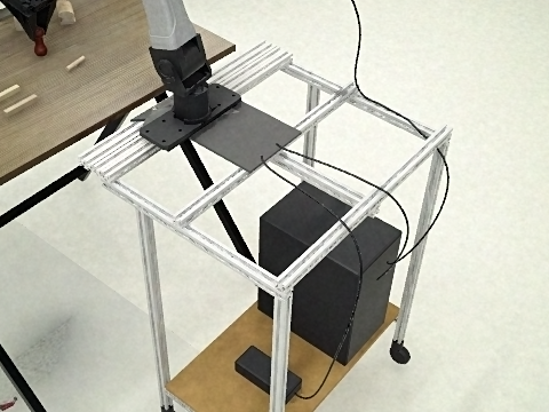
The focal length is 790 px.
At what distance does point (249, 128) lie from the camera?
4.648 ft

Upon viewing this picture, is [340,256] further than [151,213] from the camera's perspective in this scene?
Yes

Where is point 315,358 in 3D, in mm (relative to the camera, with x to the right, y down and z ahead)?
(89, 334, 1725)

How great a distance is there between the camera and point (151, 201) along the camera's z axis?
51.56 inches

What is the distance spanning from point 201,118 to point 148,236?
22.7cm

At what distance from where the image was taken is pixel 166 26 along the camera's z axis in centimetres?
128.8

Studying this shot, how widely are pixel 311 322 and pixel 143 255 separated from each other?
458 millimetres

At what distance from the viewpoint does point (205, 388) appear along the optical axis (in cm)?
166.3

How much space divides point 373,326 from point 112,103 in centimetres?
74.2

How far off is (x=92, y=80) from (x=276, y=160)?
39.7cm

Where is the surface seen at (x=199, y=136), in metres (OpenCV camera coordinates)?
(-0.132, -0.122, 1.396)

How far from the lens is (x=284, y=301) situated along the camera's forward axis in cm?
118.4

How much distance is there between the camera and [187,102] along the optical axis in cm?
136.5

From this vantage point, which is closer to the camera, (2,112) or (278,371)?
(278,371)

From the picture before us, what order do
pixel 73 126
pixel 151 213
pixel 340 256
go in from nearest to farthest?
1. pixel 151 213
2. pixel 73 126
3. pixel 340 256

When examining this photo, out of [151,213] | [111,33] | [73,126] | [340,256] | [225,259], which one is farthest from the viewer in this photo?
[111,33]

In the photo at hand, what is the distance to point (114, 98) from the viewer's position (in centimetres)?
147.4

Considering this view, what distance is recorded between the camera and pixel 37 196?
2149 mm

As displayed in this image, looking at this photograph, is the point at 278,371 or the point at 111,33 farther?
the point at 111,33

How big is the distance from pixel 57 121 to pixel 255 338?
659 millimetres

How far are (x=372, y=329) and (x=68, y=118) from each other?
2.596 ft

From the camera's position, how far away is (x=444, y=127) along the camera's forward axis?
1.447 meters

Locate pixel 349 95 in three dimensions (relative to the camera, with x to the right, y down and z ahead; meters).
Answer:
(0.146, -0.215, 1.536)
